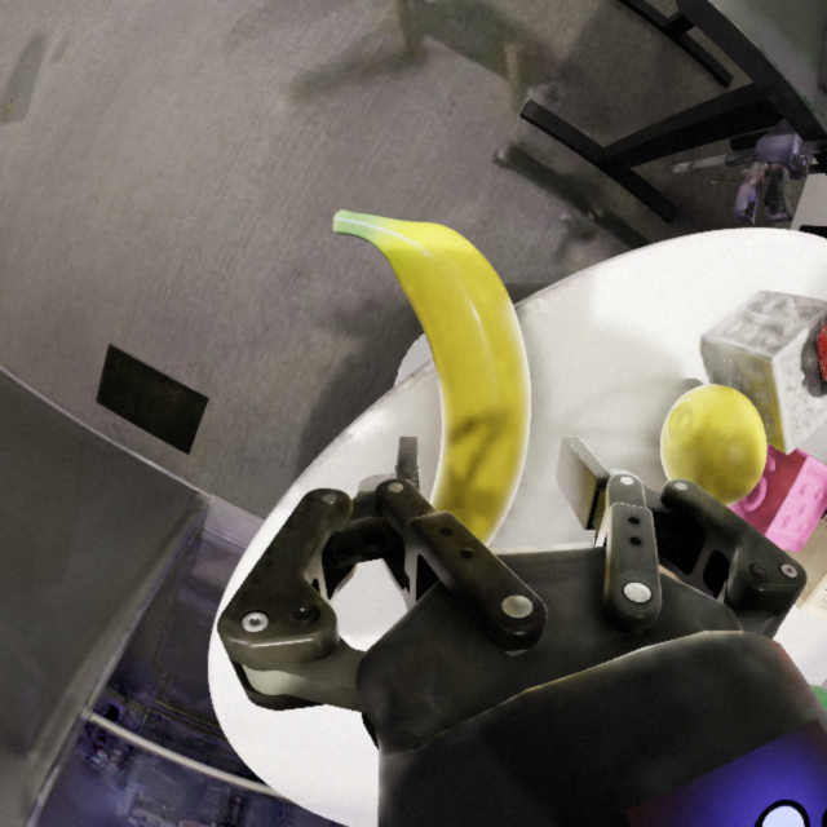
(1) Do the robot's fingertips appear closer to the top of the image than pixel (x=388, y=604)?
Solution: yes
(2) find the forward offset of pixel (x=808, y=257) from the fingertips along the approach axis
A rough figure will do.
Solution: 0.03 metres
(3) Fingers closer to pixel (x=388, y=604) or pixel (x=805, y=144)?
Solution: pixel (x=388, y=604)
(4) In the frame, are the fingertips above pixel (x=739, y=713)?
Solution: yes
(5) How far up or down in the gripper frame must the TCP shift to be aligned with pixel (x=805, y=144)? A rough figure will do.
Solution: up: 0.24 metres
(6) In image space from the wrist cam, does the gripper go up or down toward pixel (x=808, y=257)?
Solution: up
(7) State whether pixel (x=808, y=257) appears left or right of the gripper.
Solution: right
